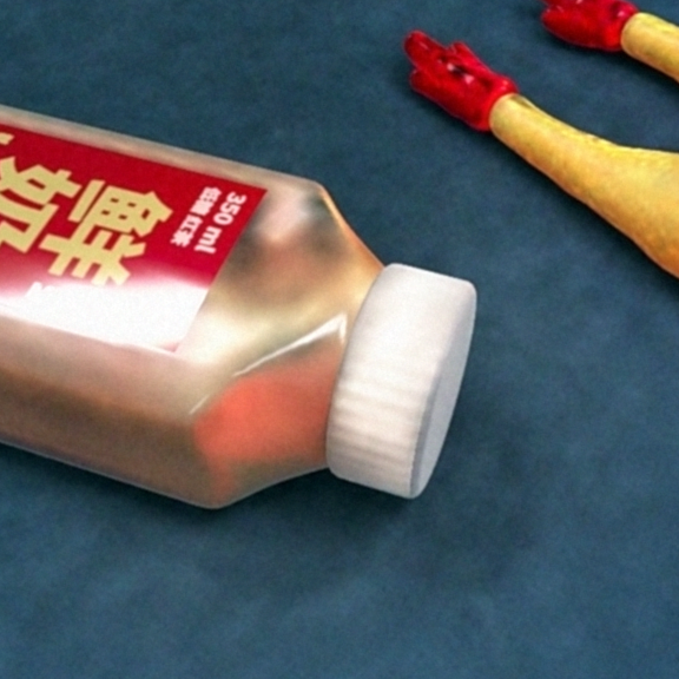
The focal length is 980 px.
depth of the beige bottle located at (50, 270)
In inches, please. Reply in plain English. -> About 7 in.
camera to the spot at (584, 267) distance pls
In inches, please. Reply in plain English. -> 9 in from the camera.
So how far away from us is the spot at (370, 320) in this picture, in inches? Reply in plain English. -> 7 in.
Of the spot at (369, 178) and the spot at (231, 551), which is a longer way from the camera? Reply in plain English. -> The spot at (369, 178), by depth.
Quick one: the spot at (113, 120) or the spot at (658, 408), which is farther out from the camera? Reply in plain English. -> I'd go with the spot at (113, 120).
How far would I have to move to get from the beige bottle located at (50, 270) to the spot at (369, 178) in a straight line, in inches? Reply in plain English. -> Around 4 in.
